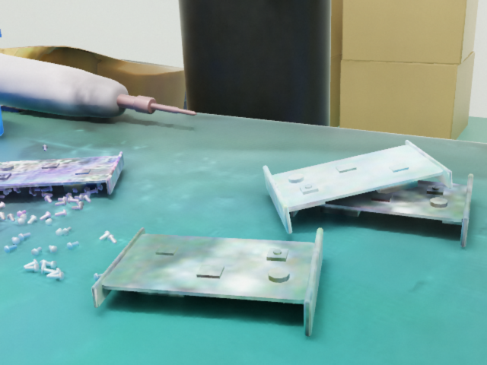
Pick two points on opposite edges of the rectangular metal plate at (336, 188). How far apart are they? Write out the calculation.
Actual size ≈ 6.6 cm
Endpoints: (272, 200), (447, 168)
Apparent size = √((447 − 272)² + (200 − 168)²) = 178 px
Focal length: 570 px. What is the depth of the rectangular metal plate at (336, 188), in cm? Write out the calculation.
Distance = focal length × actual size ÷ apparent size = 570 × 6.6 ÷ 178 = 21.1 cm
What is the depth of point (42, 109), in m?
0.397
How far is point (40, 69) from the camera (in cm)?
39.0
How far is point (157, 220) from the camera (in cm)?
22.7
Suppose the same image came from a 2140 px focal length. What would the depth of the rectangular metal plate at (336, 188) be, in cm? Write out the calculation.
Distance = focal length × actual size ÷ apparent size = 2140 × 6.6 ÷ 178 = 79.3 cm
